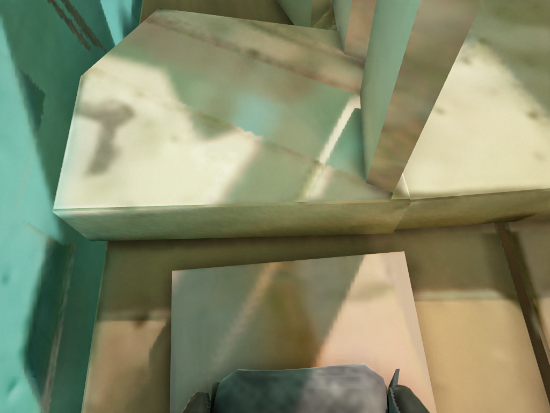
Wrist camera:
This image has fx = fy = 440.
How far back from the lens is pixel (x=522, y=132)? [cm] 14.3 cm.
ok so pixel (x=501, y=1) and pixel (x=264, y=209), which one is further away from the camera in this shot Pixel (x=501, y=1).
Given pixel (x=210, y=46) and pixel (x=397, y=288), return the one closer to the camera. Pixel (x=397, y=288).
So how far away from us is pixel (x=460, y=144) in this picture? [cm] 14.3 cm.
